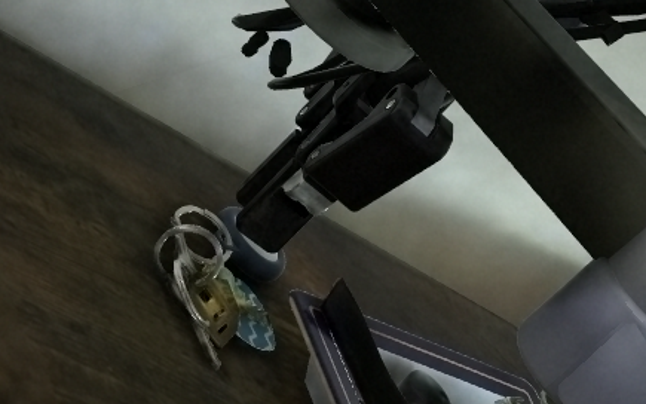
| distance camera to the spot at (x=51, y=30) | 1205 millimeters |
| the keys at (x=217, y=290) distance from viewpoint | 1149 millimeters |
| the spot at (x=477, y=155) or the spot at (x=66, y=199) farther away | the spot at (x=477, y=155) |
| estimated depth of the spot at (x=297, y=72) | 1249 millimeters |
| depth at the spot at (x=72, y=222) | 1118 millimeters |
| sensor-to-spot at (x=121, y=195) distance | 1164 millimeters |
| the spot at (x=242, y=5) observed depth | 1217 millimeters |
